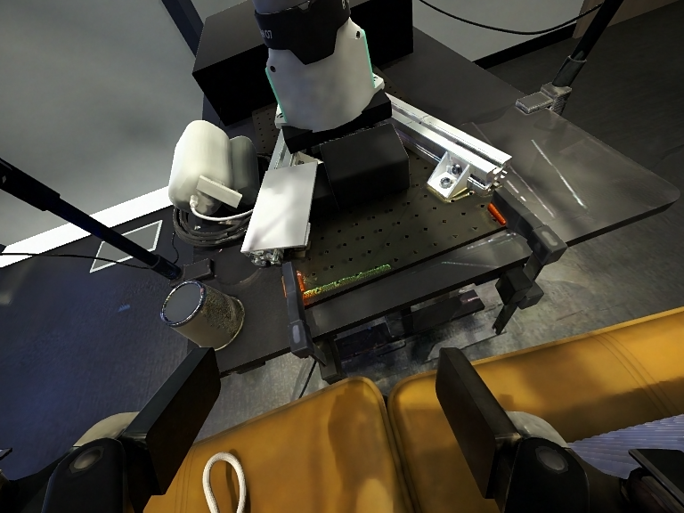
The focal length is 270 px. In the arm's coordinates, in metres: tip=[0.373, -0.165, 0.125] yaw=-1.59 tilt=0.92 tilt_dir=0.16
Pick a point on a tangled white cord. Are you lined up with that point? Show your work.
Tangled white cord: pixel (238, 467)
Going straight down, the gripper lands at: (380, 397)
Error right in the picture ≈ -0.148 m
Error up in the picture ≈ -0.055 m
Picture right, in the arm's axes = (cos(yaw), sin(yaw)) = (cos(-1.59), sin(-1.59)) = (-0.019, -1.000)
Picture up, in the arm's axes = (-sin(yaw), cos(yaw)) = (1.000, -0.019)
Move = error right * picture right + error up * picture up = -0.148 * (-0.019, -1.000) + (-0.055) * (1.000, -0.019) = (-0.052, 0.149) m
Goal = tip + move = (0.373, -0.165) + (-0.052, 0.149) = (0.321, -0.016) m
Length of the move = sqrt((-0.052)^2 + 0.149^2) = 0.158 m
Lined up (within 0.02 m)? 0.158 >= 0.02, so no
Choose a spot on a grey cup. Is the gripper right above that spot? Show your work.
Grey cup: pixel (225, 314)
Going straight down, the gripper lands at: (380, 397)
Error right in the picture ≈ -0.170 m
Error up in the picture ≈ 0.089 m
Picture right, in the arm's axes = (cos(yaw), sin(yaw)) = (cos(-1.59), sin(-1.59)) = (-0.019, -1.000)
Picture up, in the arm's axes = (-sin(yaw), cos(yaw)) = (1.000, -0.019)
Move = error right * picture right + error up * picture up = -0.170 * (-0.019, -1.000) + 0.089 * (1.000, -0.019) = (0.092, 0.168) m
Goal = tip + move = (0.373, -0.165) + (0.092, 0.168) = (0.465, 0.003) m
Length of the move = sqrt(0.092^2 + 0.168^2) = 0.192 m
Lined up (within 0.02 m)? 0.192 >= 0.02, so no
